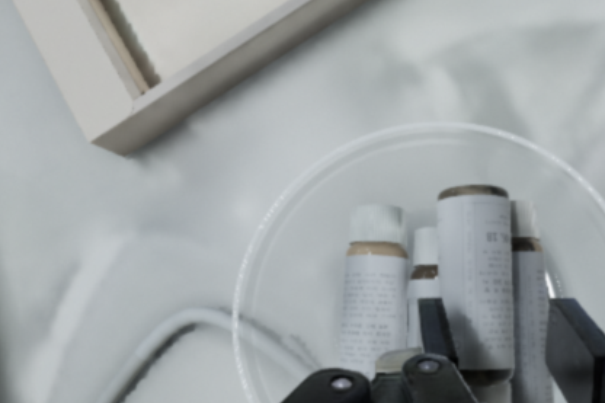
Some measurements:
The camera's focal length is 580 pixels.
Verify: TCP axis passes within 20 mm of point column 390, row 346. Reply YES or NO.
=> NO
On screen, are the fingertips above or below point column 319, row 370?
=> above
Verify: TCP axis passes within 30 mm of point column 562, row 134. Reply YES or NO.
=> NO
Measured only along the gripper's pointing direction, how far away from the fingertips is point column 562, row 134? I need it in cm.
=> 9.6
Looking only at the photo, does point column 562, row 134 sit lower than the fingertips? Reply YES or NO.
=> NO
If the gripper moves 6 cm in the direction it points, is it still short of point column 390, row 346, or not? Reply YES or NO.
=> NO
